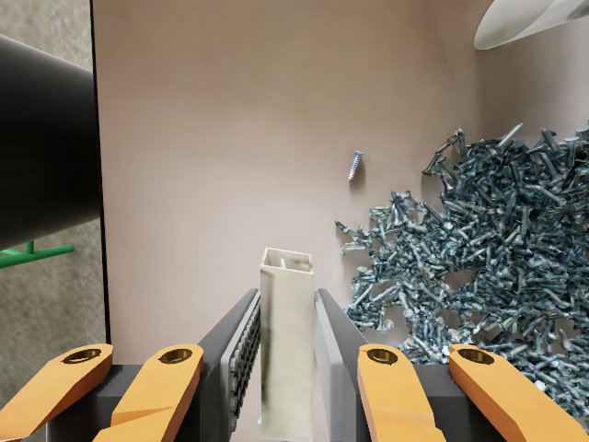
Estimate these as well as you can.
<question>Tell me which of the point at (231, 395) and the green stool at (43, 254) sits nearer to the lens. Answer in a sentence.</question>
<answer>The point at (231, 395) is nearer the lens.</answer>
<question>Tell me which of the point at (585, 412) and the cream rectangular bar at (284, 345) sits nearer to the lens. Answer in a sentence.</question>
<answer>The cream rectangular bar at (284, 345) is nearer the lens.</answer>
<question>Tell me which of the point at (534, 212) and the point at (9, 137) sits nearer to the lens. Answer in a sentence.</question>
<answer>The point at (9, 137) is nearer the lens.</answer>
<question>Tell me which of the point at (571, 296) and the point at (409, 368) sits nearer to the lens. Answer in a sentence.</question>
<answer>The point at (409, 368) is nearer the lens.</answer>
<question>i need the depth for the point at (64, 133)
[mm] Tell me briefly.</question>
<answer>169 millimeters or so.</answer>
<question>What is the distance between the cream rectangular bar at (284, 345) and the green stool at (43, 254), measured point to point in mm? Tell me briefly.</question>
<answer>Estimated: 1252 millimeters.</answer>
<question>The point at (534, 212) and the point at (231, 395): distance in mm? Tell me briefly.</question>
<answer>210 millimeters</answer>
